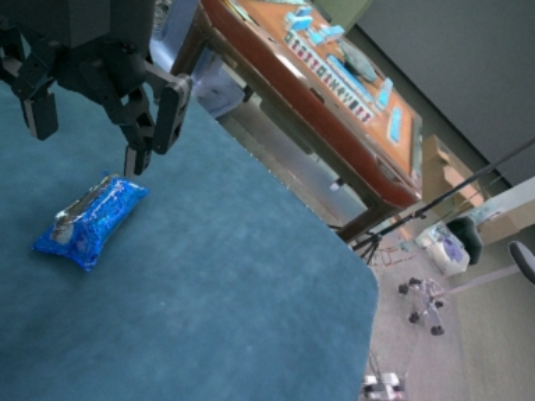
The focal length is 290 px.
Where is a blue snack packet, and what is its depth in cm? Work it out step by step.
Pixel: (82, 223)
Edge pixels: (63, 254), (121, 177)
Size in the image = √((121 − 63)² + (254 − 177)²) = 96 px
Real size ≈ 9.7 cm
Distance = focal length × real size / size in the image = 290 × 9.7 / 96 = 29.3 cm
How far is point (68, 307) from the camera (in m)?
0.273
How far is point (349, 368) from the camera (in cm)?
42.4
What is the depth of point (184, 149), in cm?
46.7
